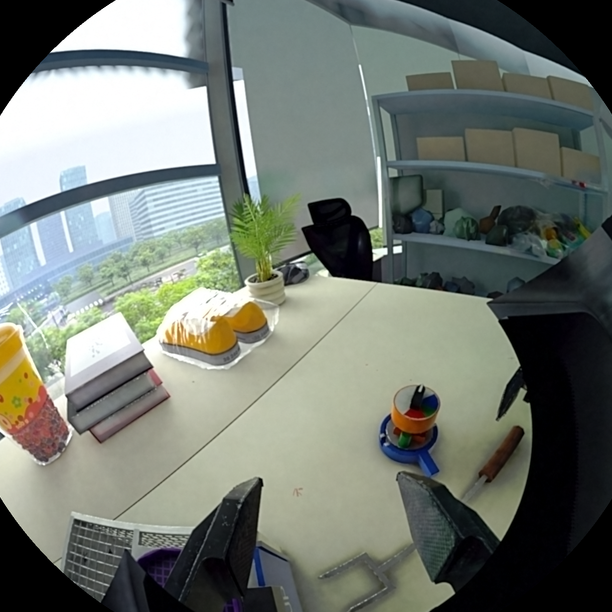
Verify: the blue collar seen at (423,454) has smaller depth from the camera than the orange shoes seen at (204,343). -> yes
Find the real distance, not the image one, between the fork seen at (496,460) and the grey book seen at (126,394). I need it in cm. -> roughly 50.6 centimetres
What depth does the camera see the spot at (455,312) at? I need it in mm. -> roughly 495 millimetres
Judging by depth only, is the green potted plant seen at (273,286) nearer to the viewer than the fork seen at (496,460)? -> no
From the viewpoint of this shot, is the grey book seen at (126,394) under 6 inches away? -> no
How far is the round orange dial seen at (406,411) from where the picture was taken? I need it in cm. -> roughly 21.4 centimetres
